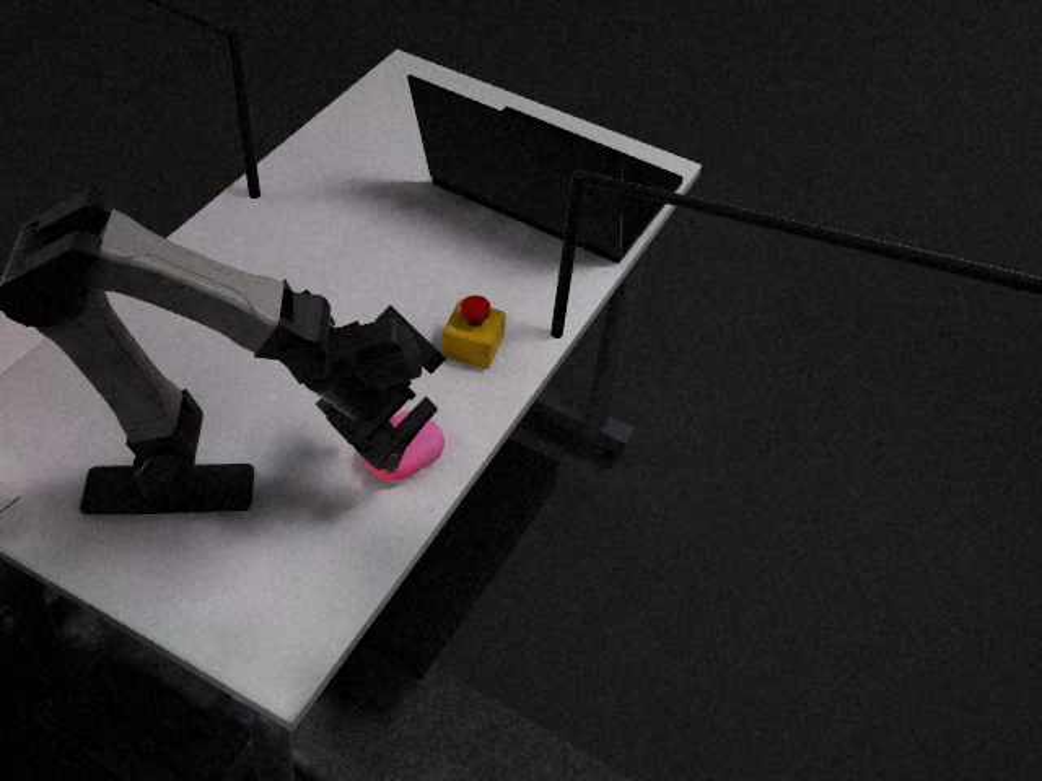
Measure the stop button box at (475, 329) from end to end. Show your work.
Physical span ≈ 9.4 cm
Endpoints: (460, 361), (489, 302)
Span in pixels = √((489 - 460)² + (361 - 302)²) = 66 px
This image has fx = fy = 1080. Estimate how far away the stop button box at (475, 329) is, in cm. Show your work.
Depth = focal length × physical span / span in pixels = 1080 × 9.4 / 66 = 153.8 cm
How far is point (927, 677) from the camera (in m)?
2.072
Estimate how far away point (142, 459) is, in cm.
122.4
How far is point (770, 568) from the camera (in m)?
2.207
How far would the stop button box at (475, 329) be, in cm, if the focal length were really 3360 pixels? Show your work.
Depth = focal length × physical span / span in pixels = 3360 × 9.4 / 66 = 478.5 cm
